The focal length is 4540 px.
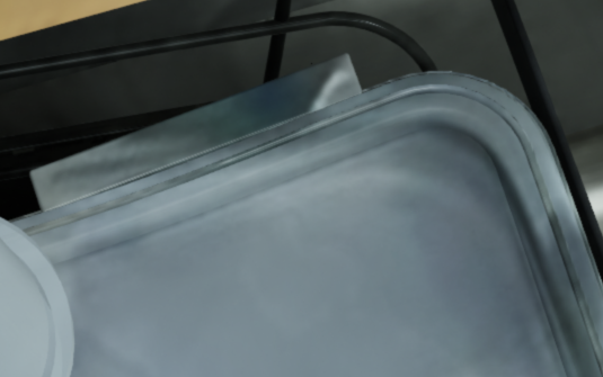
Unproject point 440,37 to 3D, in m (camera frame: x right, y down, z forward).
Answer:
(0.037, -0.041, 1.225)

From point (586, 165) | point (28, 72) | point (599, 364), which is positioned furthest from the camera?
point (586, 165)

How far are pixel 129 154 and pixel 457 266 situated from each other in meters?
0.079

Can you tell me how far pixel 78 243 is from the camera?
1.023 meters

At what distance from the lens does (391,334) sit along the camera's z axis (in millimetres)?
1011

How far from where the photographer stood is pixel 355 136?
102.9 cm

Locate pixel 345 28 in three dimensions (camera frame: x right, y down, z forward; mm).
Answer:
(12, -43, 1221)

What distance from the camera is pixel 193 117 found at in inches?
40.72

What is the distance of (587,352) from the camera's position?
3.288 feet

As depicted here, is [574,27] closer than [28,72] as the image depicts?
No

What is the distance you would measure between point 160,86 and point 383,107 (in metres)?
0.180

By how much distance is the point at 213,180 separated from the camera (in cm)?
102.7

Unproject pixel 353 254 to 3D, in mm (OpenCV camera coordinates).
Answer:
(12, 15, 1020)

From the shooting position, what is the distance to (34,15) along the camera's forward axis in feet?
1.892

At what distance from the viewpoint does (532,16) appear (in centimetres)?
123.4

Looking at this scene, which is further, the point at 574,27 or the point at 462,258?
the point at 574,27

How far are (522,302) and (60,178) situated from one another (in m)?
0.109

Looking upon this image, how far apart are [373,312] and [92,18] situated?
19.6cm

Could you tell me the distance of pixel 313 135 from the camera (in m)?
1.029

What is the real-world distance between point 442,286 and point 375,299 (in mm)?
15

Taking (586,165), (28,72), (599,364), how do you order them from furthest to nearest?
(586,165), (28,72), (599,364)
